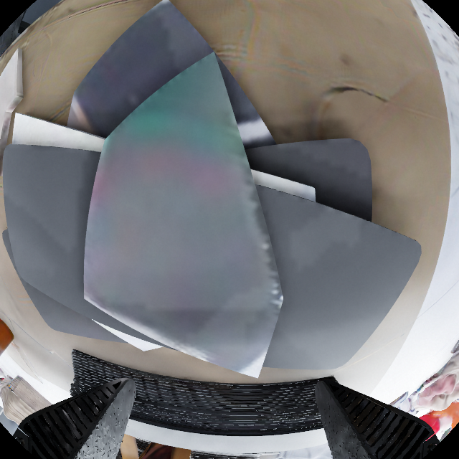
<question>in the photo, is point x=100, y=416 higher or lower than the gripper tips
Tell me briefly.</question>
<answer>Point x=100, y=416 is lower in the photo.</answer>
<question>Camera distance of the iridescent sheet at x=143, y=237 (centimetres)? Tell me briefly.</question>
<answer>The camera is 8.7 cm from the iridescent sheet at x=143, y=237.</answer>
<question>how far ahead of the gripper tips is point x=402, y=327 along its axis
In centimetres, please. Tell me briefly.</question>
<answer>4.4 cm forward.</answer>
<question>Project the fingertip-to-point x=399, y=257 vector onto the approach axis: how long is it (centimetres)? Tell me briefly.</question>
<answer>2.1 cm more.</answer>
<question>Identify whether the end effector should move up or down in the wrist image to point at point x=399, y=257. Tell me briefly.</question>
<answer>Up, in its own frame.</answer>
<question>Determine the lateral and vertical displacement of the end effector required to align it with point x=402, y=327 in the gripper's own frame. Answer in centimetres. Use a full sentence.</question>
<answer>It's 16.3 cm to the right and 3.7 cm down in the gripper's frame.</answer>
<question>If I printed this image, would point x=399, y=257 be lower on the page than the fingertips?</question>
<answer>No.</answer>
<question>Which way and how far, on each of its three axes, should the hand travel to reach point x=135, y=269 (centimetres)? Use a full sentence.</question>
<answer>That's 4.4 cm to the left, 4.0 cm up and 2.6 cm forward.</answer>
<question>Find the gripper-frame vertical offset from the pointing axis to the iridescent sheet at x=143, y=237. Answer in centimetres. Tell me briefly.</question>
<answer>It's 5.8 cm up.</answer>
